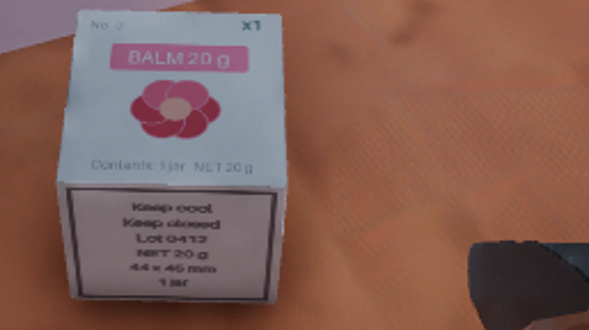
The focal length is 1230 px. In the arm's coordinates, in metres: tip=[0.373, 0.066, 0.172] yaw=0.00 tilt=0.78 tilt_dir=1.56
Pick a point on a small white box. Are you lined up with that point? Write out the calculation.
Small white box: pixel (134, 143)
Where the gripper would land, going straight down: below the picture
Error right in the picture ≈ -0.009 m
Error up in the picture ≈ 0.046 m
Picture right, in the arm's axes = (cos(yaw), sin(yaw)) = (cos(0.00), sin(0.00)) = (1.000, 0.000)
Picture up, in the arm's axes = (-sin(yaw), cos(yaw)) = (0.000, 1.000)
Move = error right * picture right + error up * picture up = -0.009 * (1.000, 0.000) + 0.046 * (0.000, 1.000) = (-0.009, 0.046) m
Goal = tip + move = (0.373, 0.066) + (-0.009, 0.046) = (0.364, 0.112) m
Distance to move = sqrt((-0.009)^2 + 0.046^2) = 0.047 m
Lined up (within 0.02 m)? 0.047 >= 0.02, so no
